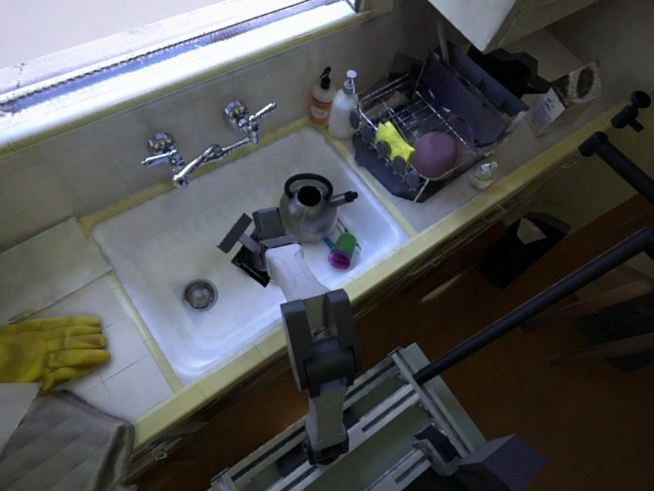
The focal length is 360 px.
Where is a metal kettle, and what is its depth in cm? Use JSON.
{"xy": [308, 198], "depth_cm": 120.8}
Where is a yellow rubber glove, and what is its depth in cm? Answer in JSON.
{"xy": [31, 351], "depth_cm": 74.9}
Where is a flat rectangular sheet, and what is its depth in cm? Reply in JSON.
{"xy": [31, 287], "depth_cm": 82.1}
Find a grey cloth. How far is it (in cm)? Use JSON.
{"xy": [72, 468], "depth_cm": 69.4}
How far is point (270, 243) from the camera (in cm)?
64.8
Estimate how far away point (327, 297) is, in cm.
48.2
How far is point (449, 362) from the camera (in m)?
0.79
